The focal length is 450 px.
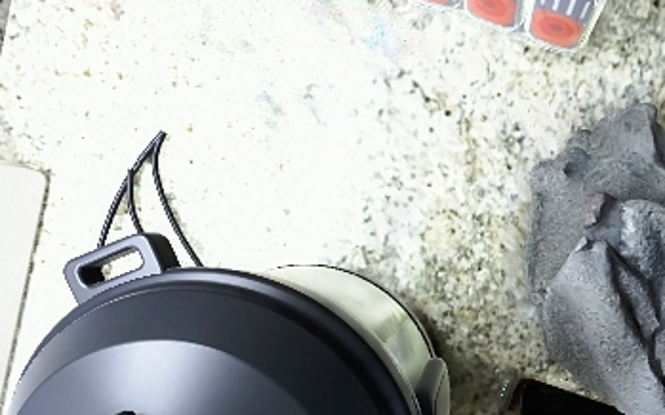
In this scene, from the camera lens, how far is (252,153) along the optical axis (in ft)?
1.755

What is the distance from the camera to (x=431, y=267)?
462 millimetres

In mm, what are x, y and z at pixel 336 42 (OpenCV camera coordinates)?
(20, -158, 509)

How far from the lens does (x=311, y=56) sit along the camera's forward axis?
0.517 metres

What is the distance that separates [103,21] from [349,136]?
27.6cm

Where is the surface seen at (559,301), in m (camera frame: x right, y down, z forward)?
(0.216, 0.088, 0.374)

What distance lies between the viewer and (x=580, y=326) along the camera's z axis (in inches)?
13.88

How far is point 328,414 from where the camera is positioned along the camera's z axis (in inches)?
9.80

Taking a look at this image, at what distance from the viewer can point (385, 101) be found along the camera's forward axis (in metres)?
0.489

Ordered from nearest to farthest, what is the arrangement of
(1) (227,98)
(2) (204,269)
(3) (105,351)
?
(3) (105,351)
(2) (204,269)
(1) (227,98)

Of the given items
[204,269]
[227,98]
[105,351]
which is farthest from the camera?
[227,98]

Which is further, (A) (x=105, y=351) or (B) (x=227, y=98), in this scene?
(B) (x=227, y=98)

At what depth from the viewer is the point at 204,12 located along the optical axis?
558 mm

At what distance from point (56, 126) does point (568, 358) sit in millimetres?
589

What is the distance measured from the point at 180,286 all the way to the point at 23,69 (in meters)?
0.417

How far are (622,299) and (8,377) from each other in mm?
676

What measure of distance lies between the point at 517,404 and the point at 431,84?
3.607 ft

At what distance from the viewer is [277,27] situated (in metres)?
0.531

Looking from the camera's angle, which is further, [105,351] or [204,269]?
[204,269]

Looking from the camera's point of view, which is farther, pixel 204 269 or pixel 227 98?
pixel 227 98

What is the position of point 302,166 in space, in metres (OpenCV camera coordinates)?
(-0.017, -0.036, 0.516)

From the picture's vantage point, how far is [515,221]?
43.5 centimetres

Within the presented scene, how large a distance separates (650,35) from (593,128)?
0.337ft
